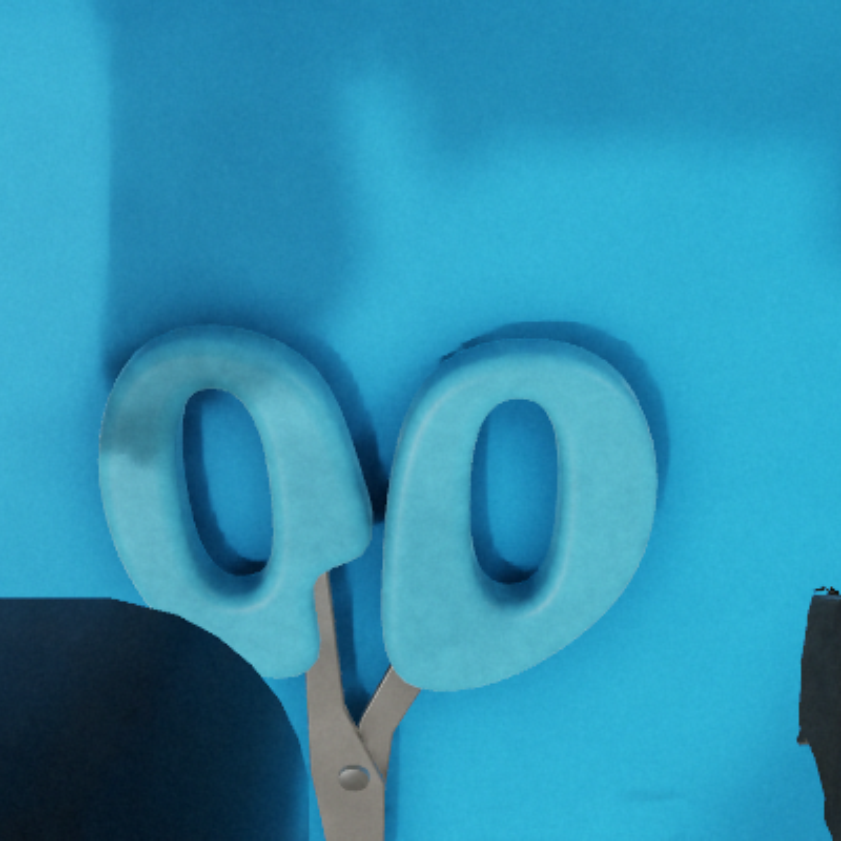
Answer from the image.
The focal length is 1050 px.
**To get the tool pointing straight at the blue scissors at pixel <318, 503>, which way do I go and by how much?**
left: 6 mm / up: 9 mm

**How far in front of the end effector tip, along its axis, is the blue scissors?
(1) 56 mm
(2) 32 mm**
2

**aim check on the spot at pixel <171, 549>, tolerance 10 mm
(1) Yes
(2) No**
2

**How far forward is the spot at pixel <339, 837>, measured from the fingertips along where the gripper points?
(1) 54 mm
(2) 115 mm**
1

**how far ahead of the gripper tips is the spot at pixel <171, 549> along its axis
(1) 10 mm
(2) 5 mm
(3) 19 mm
(4) 35 mm**
4

